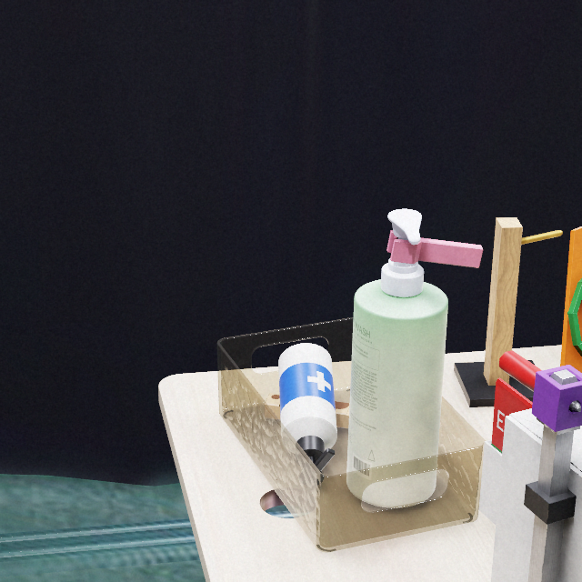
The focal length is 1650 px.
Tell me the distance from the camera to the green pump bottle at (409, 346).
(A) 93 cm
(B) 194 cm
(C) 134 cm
C
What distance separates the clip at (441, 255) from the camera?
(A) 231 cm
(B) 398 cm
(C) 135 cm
C
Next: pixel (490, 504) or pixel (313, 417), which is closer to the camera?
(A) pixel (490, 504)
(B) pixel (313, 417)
A
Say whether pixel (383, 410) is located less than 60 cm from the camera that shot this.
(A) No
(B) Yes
A
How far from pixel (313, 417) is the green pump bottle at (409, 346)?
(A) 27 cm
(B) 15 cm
B
